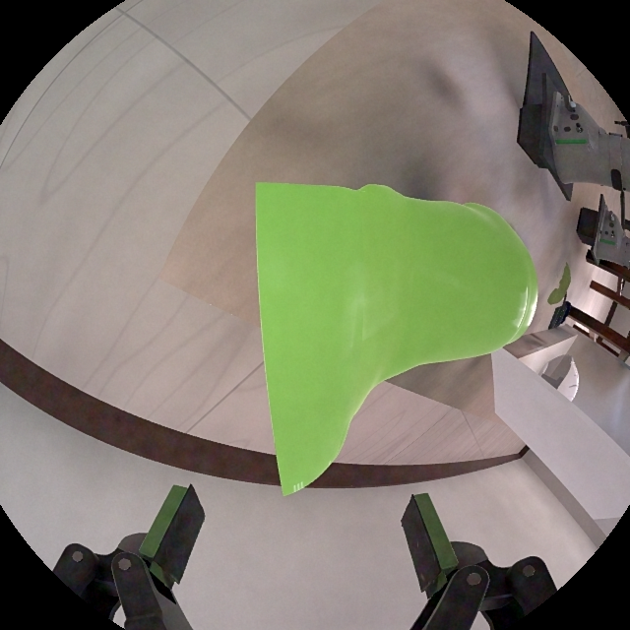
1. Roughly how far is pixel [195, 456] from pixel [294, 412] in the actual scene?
14.1 inches.
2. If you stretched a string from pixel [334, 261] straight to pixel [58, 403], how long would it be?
20.2 inches.
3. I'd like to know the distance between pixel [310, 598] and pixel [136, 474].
14.5 inches.
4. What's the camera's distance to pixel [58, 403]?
10.3 inches.
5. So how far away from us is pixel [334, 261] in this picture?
7.2 inches.
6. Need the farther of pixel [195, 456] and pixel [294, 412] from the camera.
Pixel [195, 456].
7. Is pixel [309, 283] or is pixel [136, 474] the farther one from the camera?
Pixel [136, 474].
